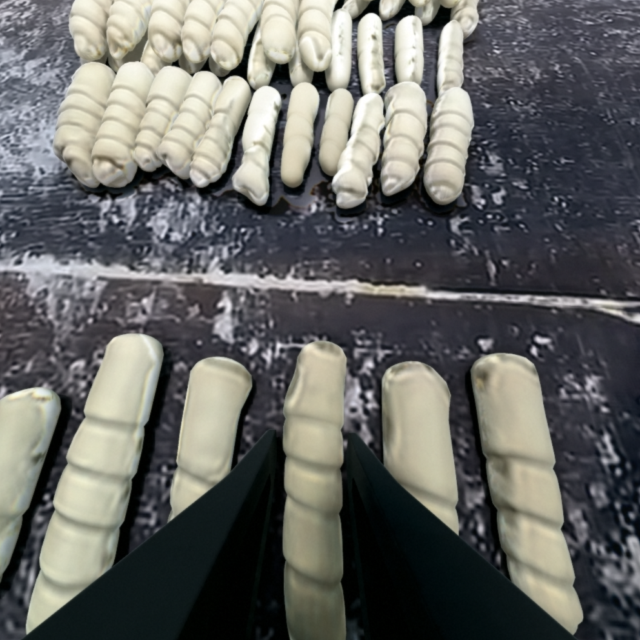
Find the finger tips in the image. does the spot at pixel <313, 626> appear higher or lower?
lower
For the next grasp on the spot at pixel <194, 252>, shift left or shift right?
left
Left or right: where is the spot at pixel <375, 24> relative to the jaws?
right
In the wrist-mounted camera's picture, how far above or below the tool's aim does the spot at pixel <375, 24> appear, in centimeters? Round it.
up: 22 cm
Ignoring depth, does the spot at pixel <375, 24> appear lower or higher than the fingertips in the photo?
higher
